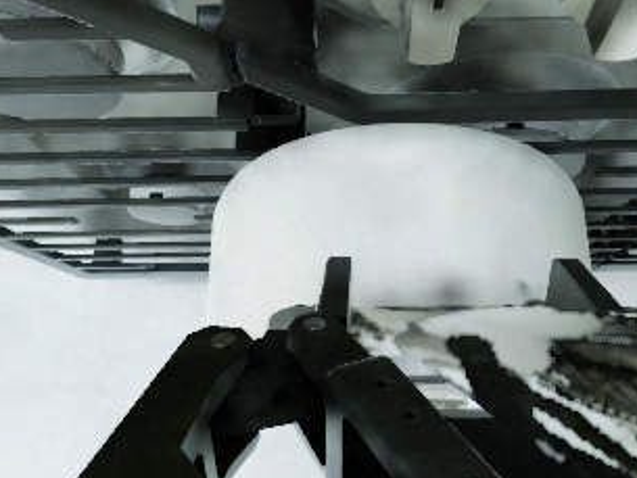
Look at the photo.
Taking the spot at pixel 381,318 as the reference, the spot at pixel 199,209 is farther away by 28.2 centimeters.
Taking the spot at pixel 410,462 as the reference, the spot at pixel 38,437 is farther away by 56.3 centimeters.
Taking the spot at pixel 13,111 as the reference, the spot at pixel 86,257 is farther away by 20.1 centimeters.
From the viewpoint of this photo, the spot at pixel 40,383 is 63.1 centimeters away.
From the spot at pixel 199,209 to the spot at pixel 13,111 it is 17.6 centimeters.
